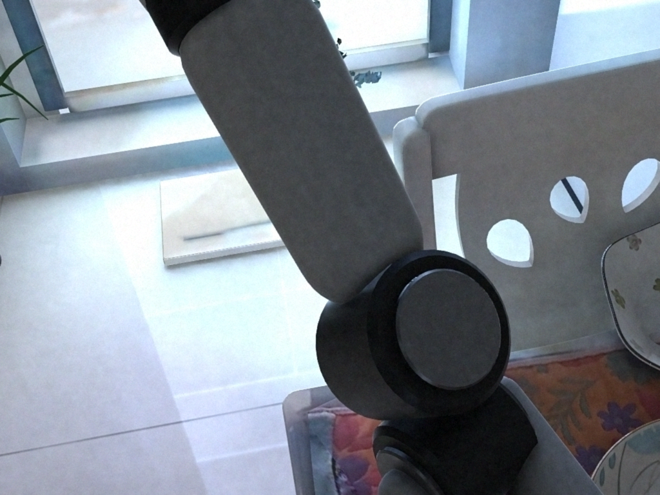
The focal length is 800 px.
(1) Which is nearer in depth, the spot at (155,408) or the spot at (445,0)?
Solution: the spot at (155,408)
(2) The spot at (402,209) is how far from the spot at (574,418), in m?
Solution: about 0.36 m
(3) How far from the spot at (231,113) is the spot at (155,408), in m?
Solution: about 1.30 m
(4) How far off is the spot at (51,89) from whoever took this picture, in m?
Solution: about 2.01 m
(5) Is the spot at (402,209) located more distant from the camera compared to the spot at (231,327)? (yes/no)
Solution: no
